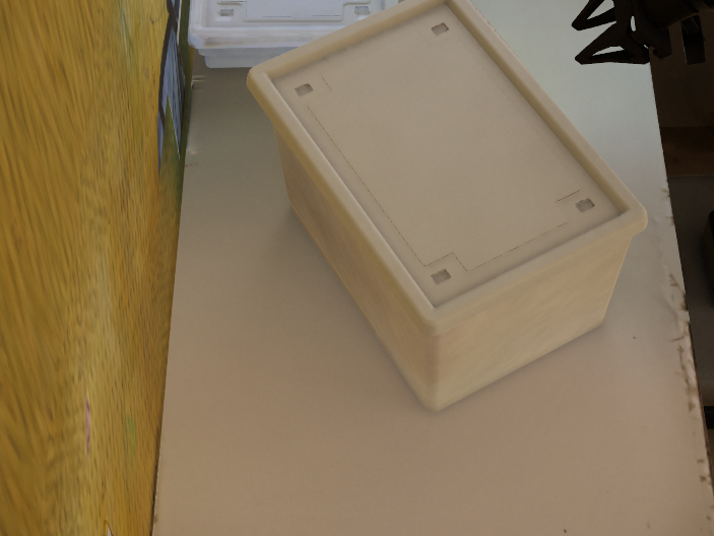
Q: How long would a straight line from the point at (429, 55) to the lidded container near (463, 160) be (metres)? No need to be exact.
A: 0.2 m
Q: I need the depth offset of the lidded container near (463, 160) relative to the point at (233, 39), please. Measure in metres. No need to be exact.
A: -0.4 m
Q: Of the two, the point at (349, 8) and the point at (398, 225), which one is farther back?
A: the point at (349, 8)
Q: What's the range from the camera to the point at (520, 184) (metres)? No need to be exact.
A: 1.9 m
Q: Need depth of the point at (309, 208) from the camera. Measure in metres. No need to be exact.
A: 2.1 m
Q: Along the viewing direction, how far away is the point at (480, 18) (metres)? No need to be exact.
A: 2.0 m
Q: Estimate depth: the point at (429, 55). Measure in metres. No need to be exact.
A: 2.0 m
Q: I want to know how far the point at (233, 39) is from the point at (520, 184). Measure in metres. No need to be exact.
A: 0.6 m
